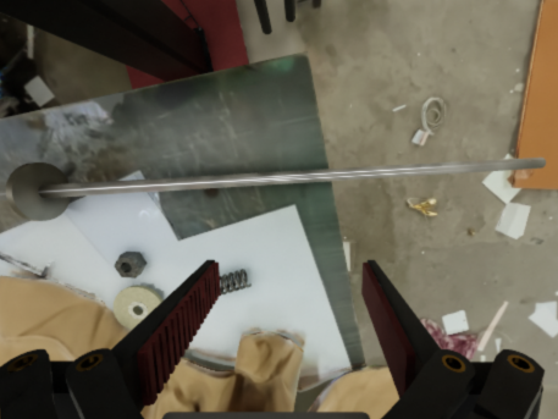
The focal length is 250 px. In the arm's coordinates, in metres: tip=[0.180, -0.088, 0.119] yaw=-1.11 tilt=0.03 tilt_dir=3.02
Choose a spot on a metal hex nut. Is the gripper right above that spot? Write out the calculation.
Metal hex nut: at (136, 265)
Where the gripper would land: (302, 208)
Error right in the image: about -0.207 m
Error up in the image: about -0.070 m
Image right, in the arm's axes = (cos(yaw), sin(yaw)) = (cos(-1.11), sin(-1.11)) = (0.445, -0.896)
Image up, in the arm's axes = (-sin(yaw), cos(yaw)) = (0.896, 0.445)
Move = error right * image right + error up * image up = -0.207 * (0.445, -0.896) + (-0.070) * (0.896, 0.445) = (-0.155, 0.154) m
Target = tip + move = (0.180, -0.088) + (-0.155, 0.154) = (0.025, 0.066) m
Length of the move = sqrt((-0.155)^2 + 0.154^2) = 0.218 m
Lined up (within 0.02 m)? 0.218 >= 0.02, so no
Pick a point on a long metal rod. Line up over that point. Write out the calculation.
Long metal rod: at (48, 191)
Where the gripper would land: (302, 208)
Error right in the image: about -0.279 m
Error up in the image: about 0.028 m
Image right, in the arm's axes = (cos(yaw), sin(yaw)) = (cos(-1.11), sin(-1.11)) = (0.445, -0.896)
Image up, in the arm's axes = (-sin(yaw), cos(yaw)) = (0.896, 0.445)
Move = error right * image right + error up * image up = -0.279 * (0.445, -0.896) + 0.028 * (0.896, 0.445) = (-0.099, 0.262) m
Target = tip + move = (0.180, -0.088) + (-0.099, 0.262) = (0.081, 0.174) m
Length of the move = sqrt((-0.099)^2 + 0.262^2) = 0.280 m
Lined up before the move (within 0.02 m)? 0.280 >= 0.02, so no
